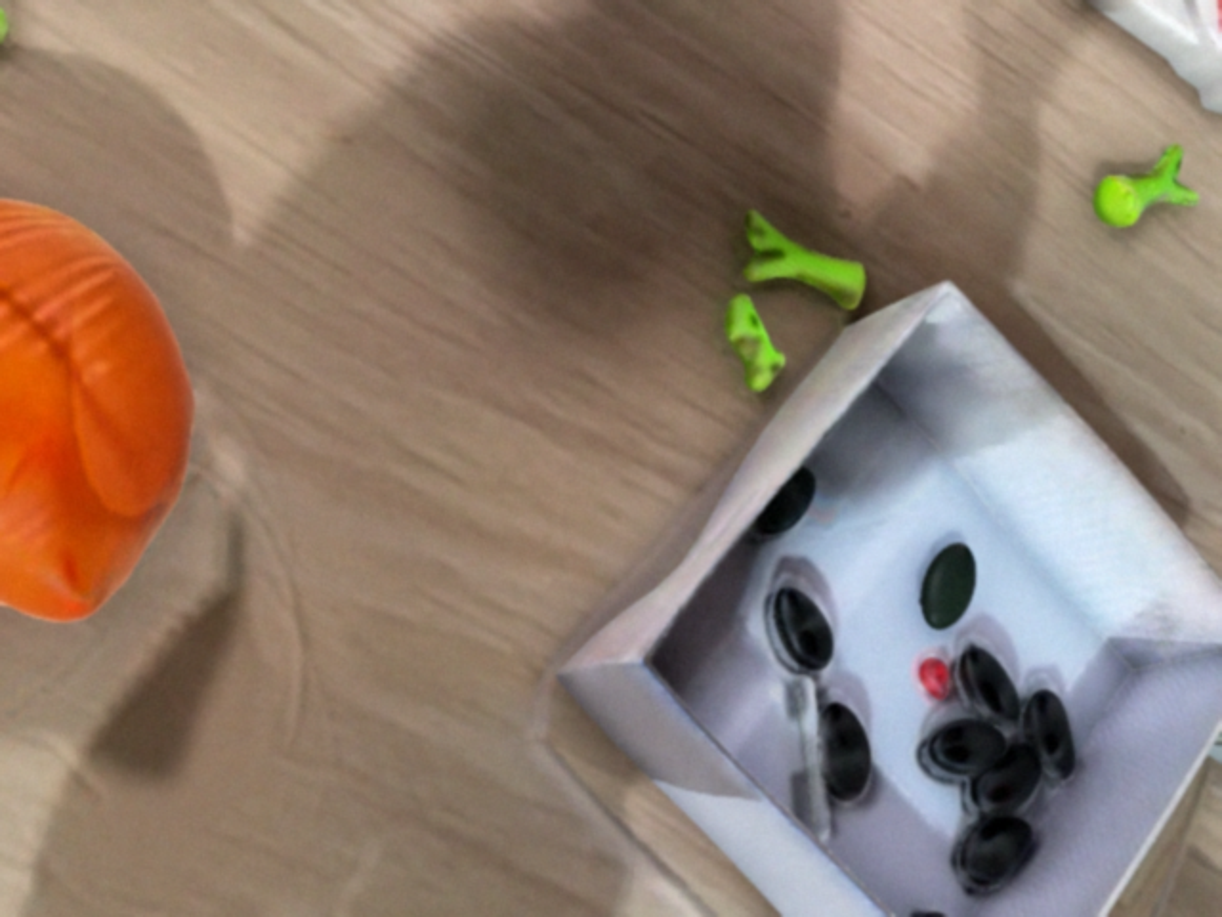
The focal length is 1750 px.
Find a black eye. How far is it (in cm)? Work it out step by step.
Location: (1041, 713)
Opposite edges: (1037, 691), (1059, 779)
Size in pixels = √((1059 - 1037)² + (779 - 691)²) = 91 px
Real size ≈ 1.3 cm
Distance = focal length · real size / size in pixels = 1750 · 1.3 / 91 = 25.0 cm
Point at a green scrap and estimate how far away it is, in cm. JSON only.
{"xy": [1123, 193], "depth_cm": 28.0}
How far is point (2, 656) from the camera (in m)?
0.21
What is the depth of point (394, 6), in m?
0.24
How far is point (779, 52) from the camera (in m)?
0.27
